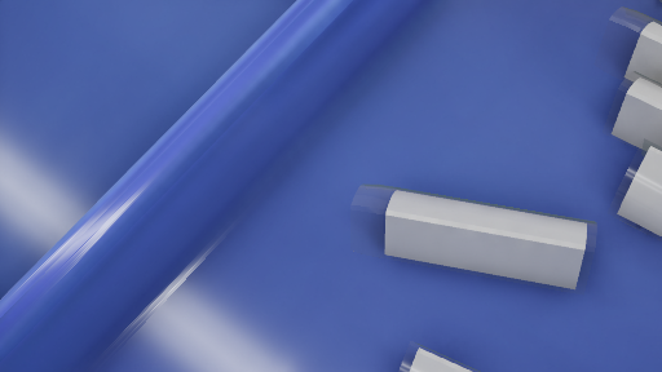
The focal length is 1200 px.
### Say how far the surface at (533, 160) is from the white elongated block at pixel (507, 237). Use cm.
About 3.8 cm.

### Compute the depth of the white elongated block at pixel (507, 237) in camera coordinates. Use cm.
Estimated at 31.5 cm.

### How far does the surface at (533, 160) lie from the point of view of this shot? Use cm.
That's 34.5 cm.

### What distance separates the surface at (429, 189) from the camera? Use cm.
Maybe 34.4 cm.

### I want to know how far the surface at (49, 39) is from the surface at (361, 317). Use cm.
It comes to 13.4 cm.

